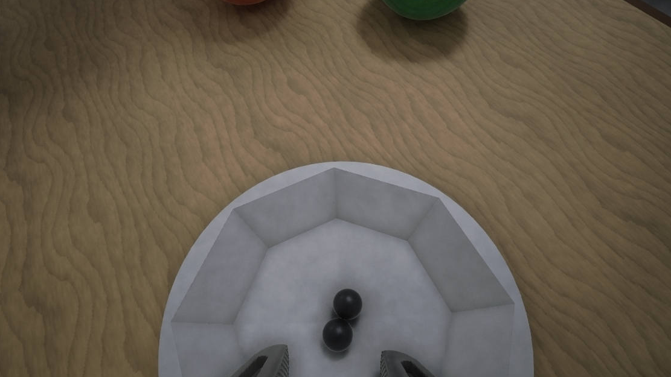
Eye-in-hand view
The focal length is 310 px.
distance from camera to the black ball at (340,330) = 0.096m.
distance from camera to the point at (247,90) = 0.164m.
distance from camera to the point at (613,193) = 0.132m.
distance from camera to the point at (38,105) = 0.162m.
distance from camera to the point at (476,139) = 0.147m.
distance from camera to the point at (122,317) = 0.111m.
